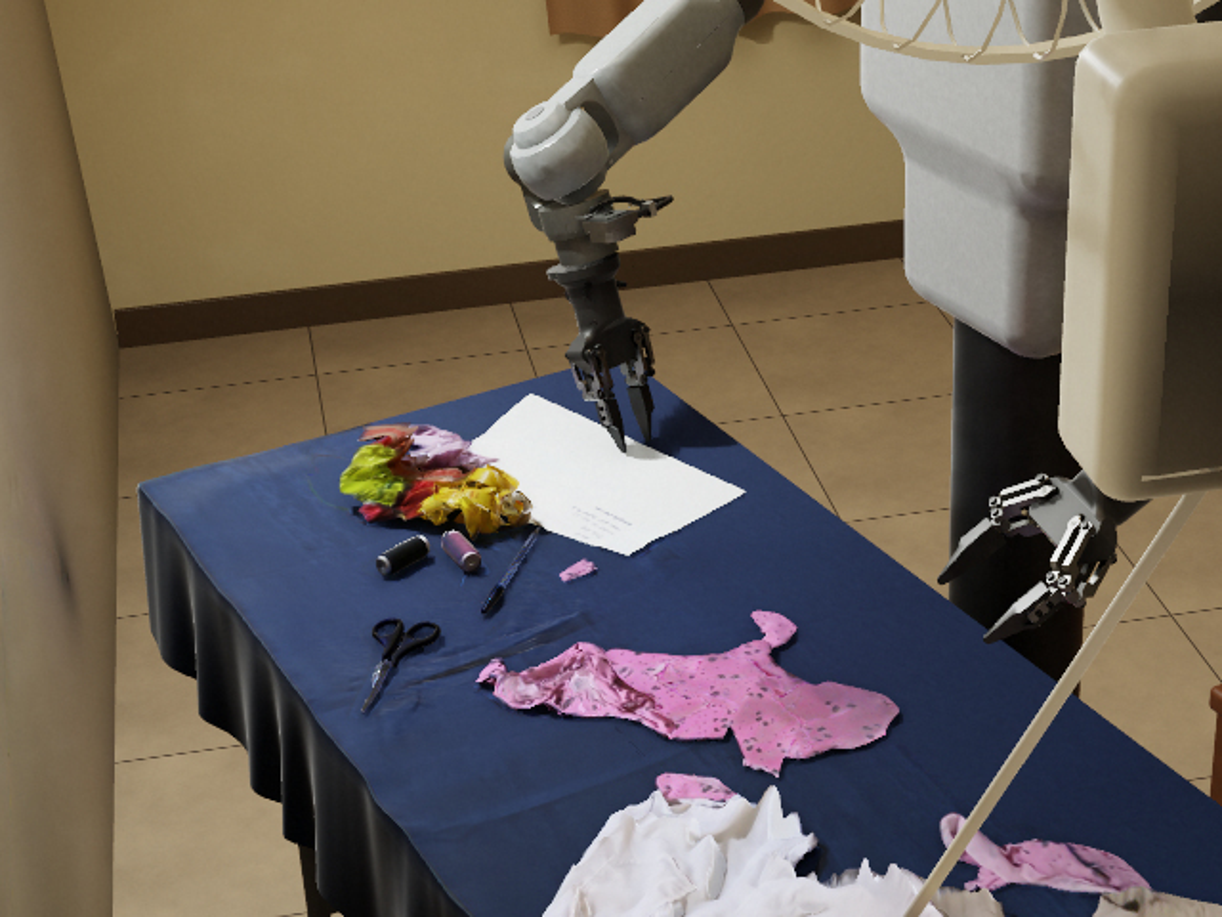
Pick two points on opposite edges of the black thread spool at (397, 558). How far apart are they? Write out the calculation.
True span ≈ 5.8 cm
Opposite edges: (376, 569), (429, 542)
Apparent span = √((429 - 376)² + (569 - 542)²) = 59 px
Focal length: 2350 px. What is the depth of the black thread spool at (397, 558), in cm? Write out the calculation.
Distance from the camera = focal length × true span / apparent span = 2350 × 5.8 / 59 = 231.0 cm
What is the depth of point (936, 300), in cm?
211.7
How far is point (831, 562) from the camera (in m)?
2.219
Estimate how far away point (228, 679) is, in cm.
227.0
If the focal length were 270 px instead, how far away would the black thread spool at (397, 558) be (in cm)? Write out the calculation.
Distance from the camera = focal length × true span / apparent span = 270 × 5.8 / 59 = 26.5 cm
